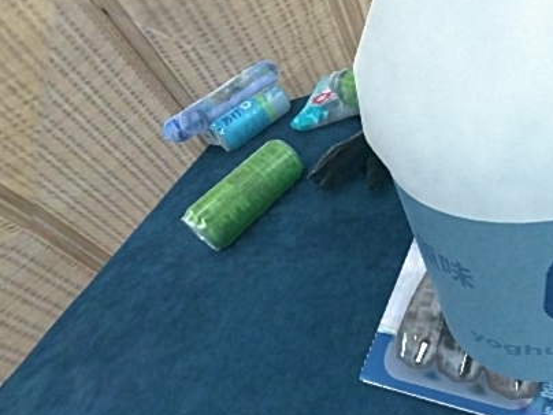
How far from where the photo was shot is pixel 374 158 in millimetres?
348

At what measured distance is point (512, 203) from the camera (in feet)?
0.14

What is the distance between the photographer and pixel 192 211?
381 mm

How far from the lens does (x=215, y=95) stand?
607 mm

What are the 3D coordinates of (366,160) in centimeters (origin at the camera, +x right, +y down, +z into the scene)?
(10.8, -5.3, 36.2)

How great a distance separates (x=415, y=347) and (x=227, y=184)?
0.895 feet

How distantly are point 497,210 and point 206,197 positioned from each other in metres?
0.36

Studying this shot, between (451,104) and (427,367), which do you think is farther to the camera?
(427,367)

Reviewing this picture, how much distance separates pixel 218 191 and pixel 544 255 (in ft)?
1.17

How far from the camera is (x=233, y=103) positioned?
2.016 feet

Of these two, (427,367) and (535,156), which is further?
(427,367)

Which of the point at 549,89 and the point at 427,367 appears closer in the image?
the point at 549,89

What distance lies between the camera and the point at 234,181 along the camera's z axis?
15.32 inches

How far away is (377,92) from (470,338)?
90 millimetres

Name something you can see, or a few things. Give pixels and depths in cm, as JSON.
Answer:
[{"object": "light purple wipes packet", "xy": [189, 123], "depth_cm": 58.2}, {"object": "bottle", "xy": [545, 14], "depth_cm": 3.0}, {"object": "blue can", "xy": [229, 129], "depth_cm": 59.4}, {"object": "green can", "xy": [245, 185], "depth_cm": 38.6}]

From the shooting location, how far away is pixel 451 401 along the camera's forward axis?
0.16 metres

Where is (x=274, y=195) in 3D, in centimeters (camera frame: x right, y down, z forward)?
(0.5, -1.3, 40.3)

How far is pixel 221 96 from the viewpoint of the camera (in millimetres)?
607
